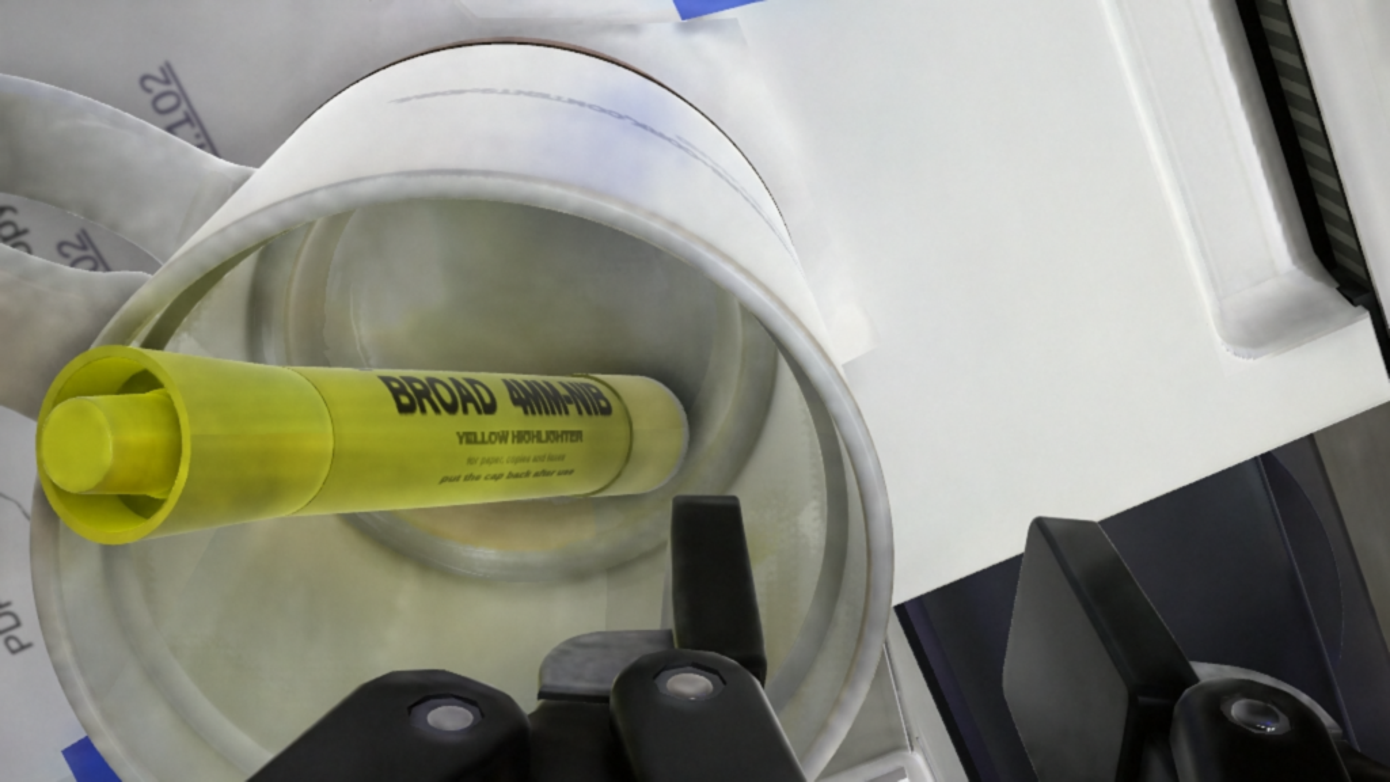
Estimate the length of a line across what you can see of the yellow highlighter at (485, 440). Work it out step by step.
Real size ≈ 1.7 cm
Endpoints: (485, 371), (485, 501)
Size in pixels = 501 − 371 = 130 px
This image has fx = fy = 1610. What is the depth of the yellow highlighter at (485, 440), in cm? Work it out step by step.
Depth = focal length × real size ÷ size in pixels = 1610 × 1.7 ÷ 130 = 21.1 cm
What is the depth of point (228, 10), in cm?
25.5
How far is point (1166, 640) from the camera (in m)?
0.146
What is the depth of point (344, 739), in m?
0.114
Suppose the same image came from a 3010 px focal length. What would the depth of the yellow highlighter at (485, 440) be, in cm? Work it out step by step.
Depth = focal length × real size ÷ size in pixels = 3010 × 1.7 ÷ 130 = 39.4 cm
